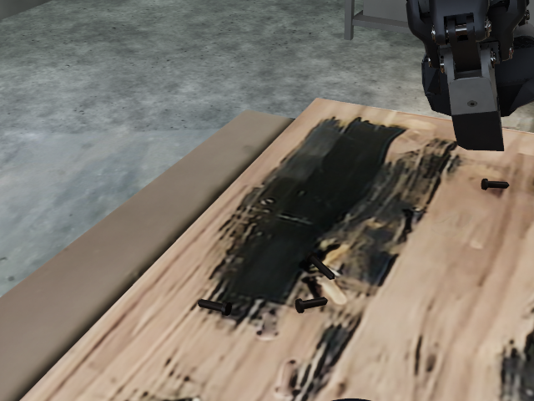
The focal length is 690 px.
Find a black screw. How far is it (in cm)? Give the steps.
Pixel: (207, 304)
Edges: (198, 306), (231, 308)
Size in the image = √((231 - 198)² + (308 - 306)²) = 33 px
Actual size ≈ 1.5 cm
Depth = focal length · actual size / size in the image = 690 · 1.5 / 33 = 31.4 cm
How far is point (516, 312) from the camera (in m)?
0.298
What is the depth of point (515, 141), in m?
0.424
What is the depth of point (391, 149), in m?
0.421
